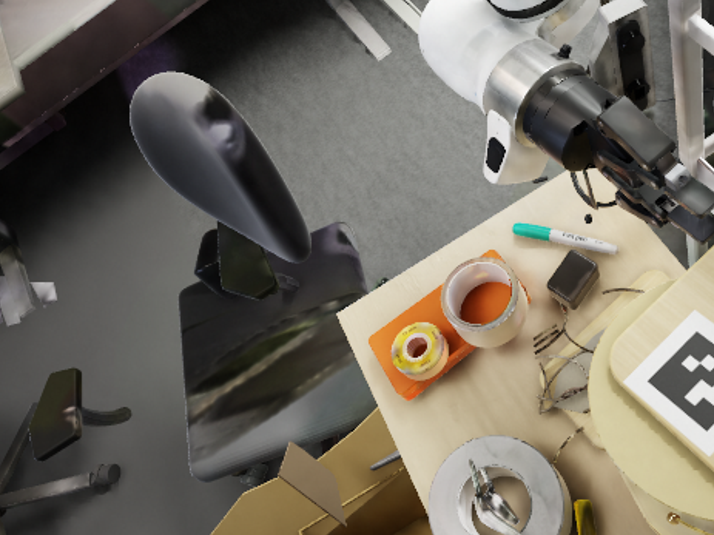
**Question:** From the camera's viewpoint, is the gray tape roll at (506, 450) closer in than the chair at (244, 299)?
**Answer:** Yes.

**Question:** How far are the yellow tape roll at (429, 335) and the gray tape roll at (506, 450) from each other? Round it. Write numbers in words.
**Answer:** Sixteen centimetres.

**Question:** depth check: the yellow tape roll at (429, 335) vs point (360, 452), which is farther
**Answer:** Point (360, 452).

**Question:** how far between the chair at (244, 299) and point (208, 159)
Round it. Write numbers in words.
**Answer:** Forty-eight centimetres.

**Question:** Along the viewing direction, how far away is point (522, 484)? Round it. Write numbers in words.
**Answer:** Eighty centimetres.

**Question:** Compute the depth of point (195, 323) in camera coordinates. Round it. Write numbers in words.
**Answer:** One hundred seventy-one centimetres.

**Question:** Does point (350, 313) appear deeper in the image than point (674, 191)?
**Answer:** Yes.

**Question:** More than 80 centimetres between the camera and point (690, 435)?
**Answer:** No.

